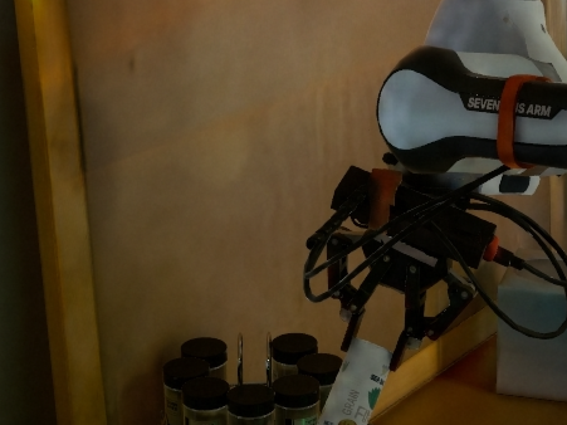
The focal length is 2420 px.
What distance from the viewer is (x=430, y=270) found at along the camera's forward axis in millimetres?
2070

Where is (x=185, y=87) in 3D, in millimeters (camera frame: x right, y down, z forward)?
(-92, -118, 2277)

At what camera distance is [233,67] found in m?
2.334

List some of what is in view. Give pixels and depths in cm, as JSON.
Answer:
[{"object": "white cylindrical container", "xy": [371, 371], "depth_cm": 209.6}]

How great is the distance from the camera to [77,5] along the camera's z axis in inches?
83.80

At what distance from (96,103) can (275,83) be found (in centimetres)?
27.8

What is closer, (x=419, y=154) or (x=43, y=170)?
(x=419, y=154)

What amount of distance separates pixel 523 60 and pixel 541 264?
87.3 cm

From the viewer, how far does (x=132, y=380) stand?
7.497ft

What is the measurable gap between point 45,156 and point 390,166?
314mm

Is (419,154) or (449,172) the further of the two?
(449,172)

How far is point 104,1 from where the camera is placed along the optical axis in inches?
85.00

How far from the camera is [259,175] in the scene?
240.1 cm

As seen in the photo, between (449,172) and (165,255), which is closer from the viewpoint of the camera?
(449,172)

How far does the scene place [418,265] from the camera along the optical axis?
6.777 ft

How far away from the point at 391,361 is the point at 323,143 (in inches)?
17.03

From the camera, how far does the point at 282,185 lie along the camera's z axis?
7.993 feet

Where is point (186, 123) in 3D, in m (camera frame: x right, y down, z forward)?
(-0.092, -0.084, 2.288)
